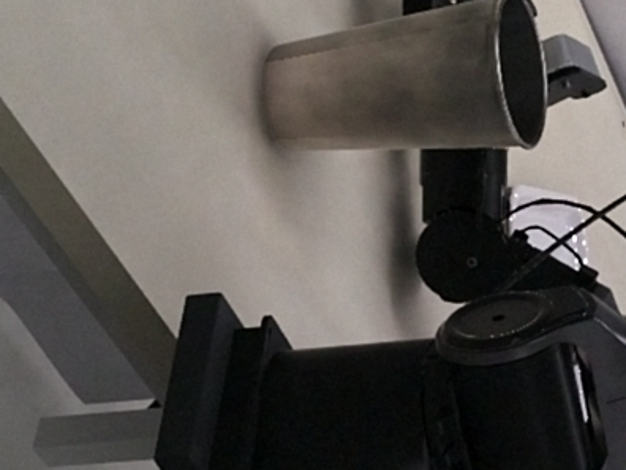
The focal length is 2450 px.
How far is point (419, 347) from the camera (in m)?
1.168
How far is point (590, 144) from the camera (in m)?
2.023
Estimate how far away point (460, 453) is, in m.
1.156
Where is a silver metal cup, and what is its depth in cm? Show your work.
Location: (443, 75)
Edge pixels: (262, 71), (545, 69)
Span in pixels = √((545 − 262)² + (71 − 69)²) = 283 px
True span ≈ 16.1 cm
Depth = focal length × true span ÷ span in pixels = 2450 × 16.1 ÷ 283 = 139.4 cm
